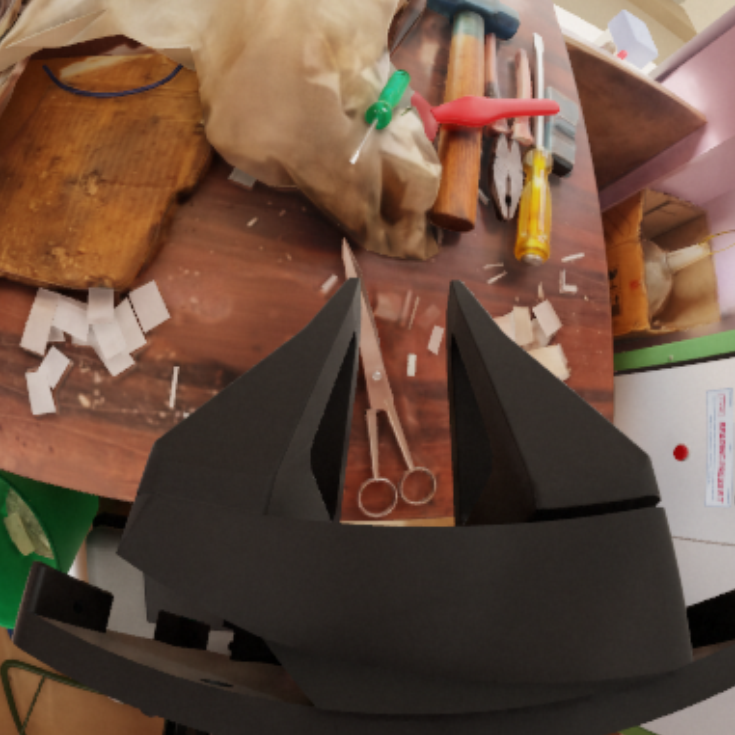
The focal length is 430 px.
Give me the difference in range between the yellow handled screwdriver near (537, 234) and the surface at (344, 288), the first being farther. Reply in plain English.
The yellow handled screwdriver near (537, 234) is 18.4 cm farther back.
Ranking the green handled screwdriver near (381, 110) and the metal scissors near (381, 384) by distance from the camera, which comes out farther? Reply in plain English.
The more distant is the metal scissors.
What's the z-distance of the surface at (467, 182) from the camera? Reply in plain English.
I'd estimate 27.8 cm.
